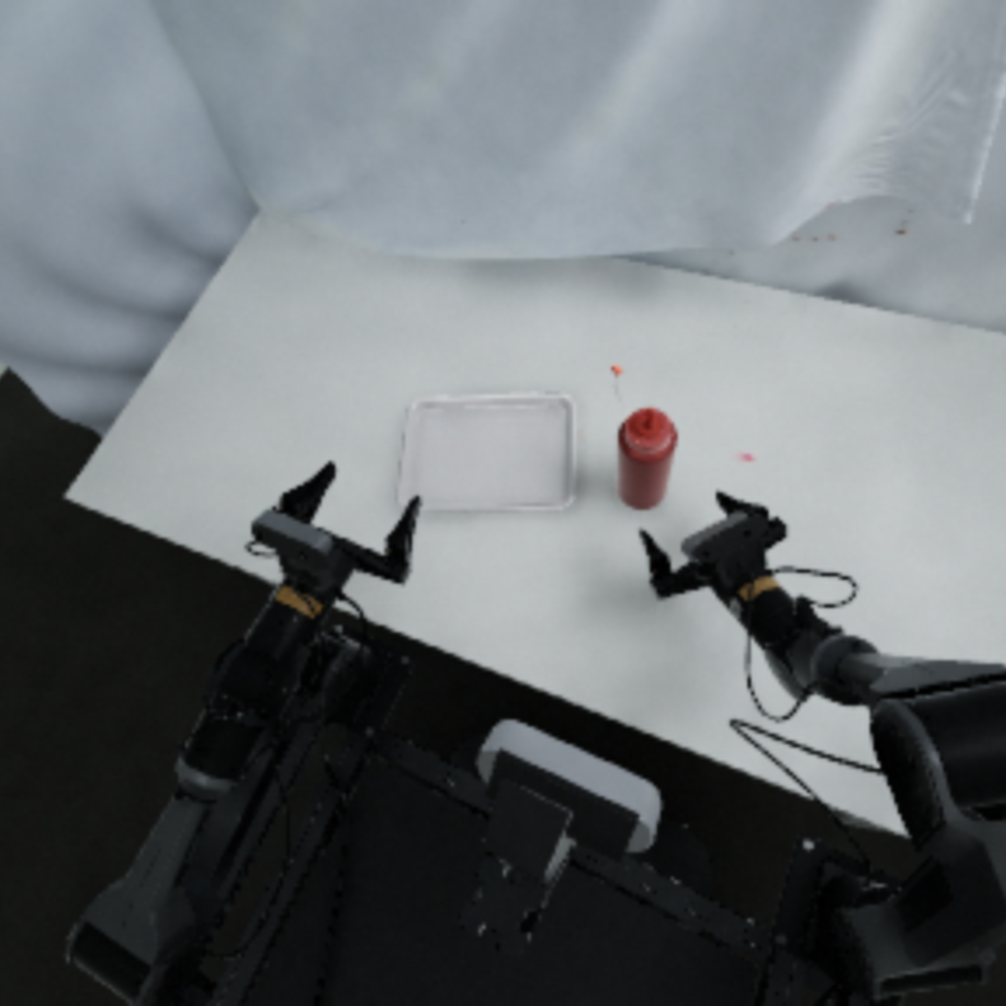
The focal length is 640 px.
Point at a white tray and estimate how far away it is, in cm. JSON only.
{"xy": [490, 441], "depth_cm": 95.8}
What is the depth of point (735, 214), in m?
0.794
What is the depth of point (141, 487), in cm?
102.3
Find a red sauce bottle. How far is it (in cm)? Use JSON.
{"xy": [633, 466], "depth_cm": 76.7}
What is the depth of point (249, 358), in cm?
109.7
